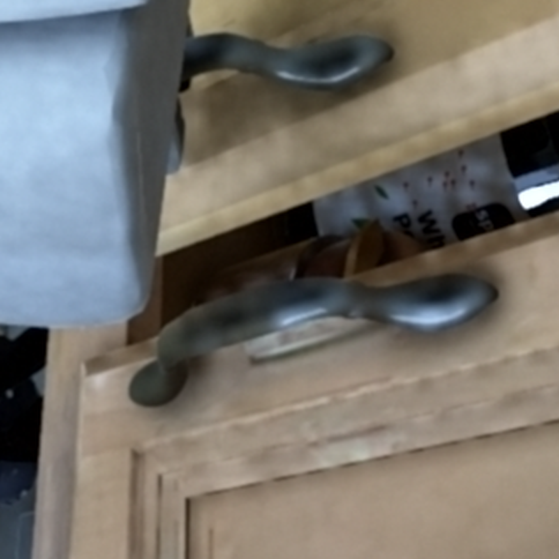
Prompt: Straight-line distance, the surface at [402, 249] to the surface at [339, 487]?
A: 14 centimeters B: 75 centimeters C: 43 centimeters D: 25 centimeters
Response: A: 14 centimeters

Prompt: How far is the surface at [62, 342] from the surface at [475, 422]?
A: 9 centimeters B: 18 centimeters
Response: B: 18 centimeters

Prompt: Tell me the distance from the viewpoint to the surface at [475, 422].
A: 63 centimeters B: 33 centimeters
Response: B: 33 centimeters

